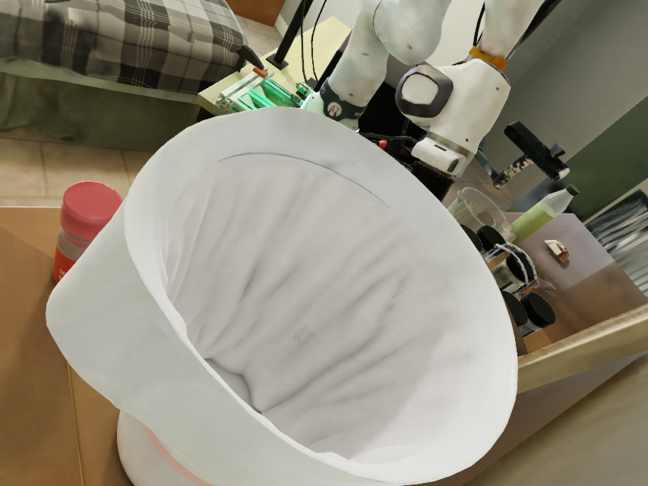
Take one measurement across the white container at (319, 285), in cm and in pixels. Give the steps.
True size ≈ 27.3 cm
Opposite edges: (49, 296), (501, 296)
Size in the image = 501 - 49 = 452 px
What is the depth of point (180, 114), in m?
1.801
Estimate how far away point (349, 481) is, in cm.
16.3
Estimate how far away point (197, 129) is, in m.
0.229
